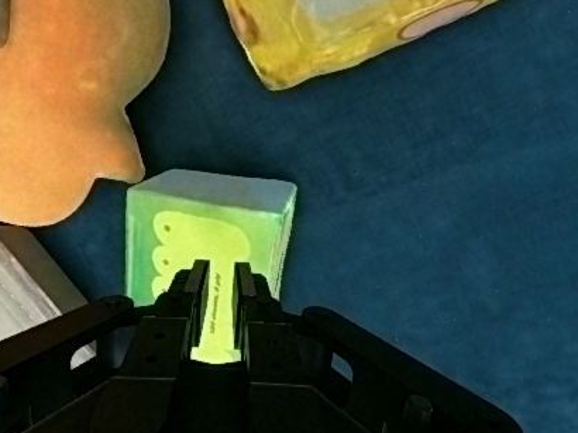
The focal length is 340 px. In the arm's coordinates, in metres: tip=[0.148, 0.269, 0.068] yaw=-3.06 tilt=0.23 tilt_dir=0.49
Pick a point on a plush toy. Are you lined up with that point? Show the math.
Plush toy: at (21, 110)
Spot straight below the gripper: (240, 247)
Offset right in the picture ~ -0.124 m
Offset up in the picture ~ 0.063 m
Picture right, in the arm's axes = (cos(yaw), sin(yaw)) = (cos(-3.06), sin(-3.06)) = (-0.997, -0.082)
Picture up, in the arm's axes = (-sin(yaw), cos(yaw)) = (0.082, -0.997)
Move = offset right * picture right + offset up * picture up = -0.124 * (-0.997, -0.082) + 0.063 * (0.082, -0.997) = (0.129, -0.053) m
New position = tip + move = (0.148, 0.269) + (0.129, -0.053) = (0.277, 0.216) m
Distance to move = sqrt(0.129**2 + (-0.053)**2) = 0.139 m
Lined up (within 0.02 m)? 0.139 >= 0.02, so no
